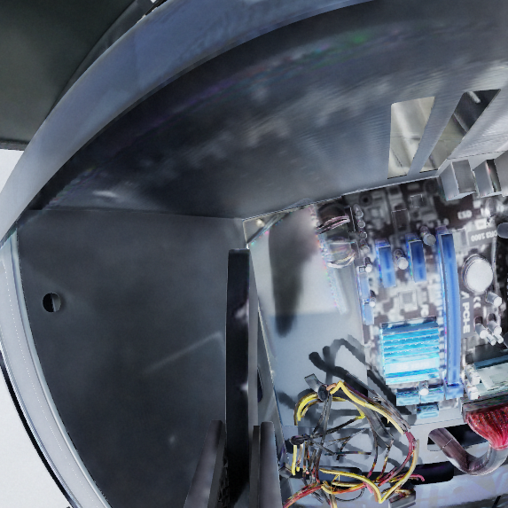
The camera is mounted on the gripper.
The main power plug near [501, 425] is at a depth of 4.0 in.
Compared with the fingertips, the main power plug near [501, 425] sits off to the side by 6.1 in right.
In the eye-in-hand camera, the up/down gap between the gripper's aim and the main power plug near [501, 425] is 1.7 in down.
